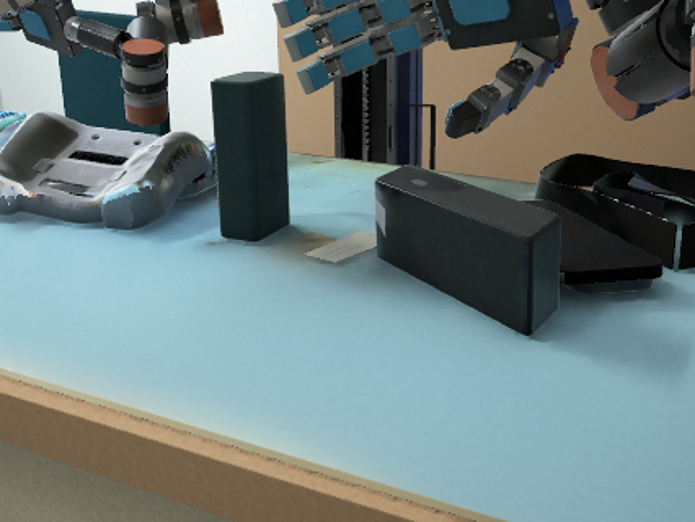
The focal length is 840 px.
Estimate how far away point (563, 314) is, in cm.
51.0
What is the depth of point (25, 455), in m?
0.449
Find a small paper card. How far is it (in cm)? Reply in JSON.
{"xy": [341, 250], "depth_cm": 60.4}
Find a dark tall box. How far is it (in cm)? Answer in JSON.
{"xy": [263, 199], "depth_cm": 62.0}
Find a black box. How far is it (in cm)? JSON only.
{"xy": [485, 269], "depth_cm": 49.5}
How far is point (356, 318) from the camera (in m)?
0.502
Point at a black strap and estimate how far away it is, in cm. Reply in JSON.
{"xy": [619, 204], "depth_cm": 62.0}
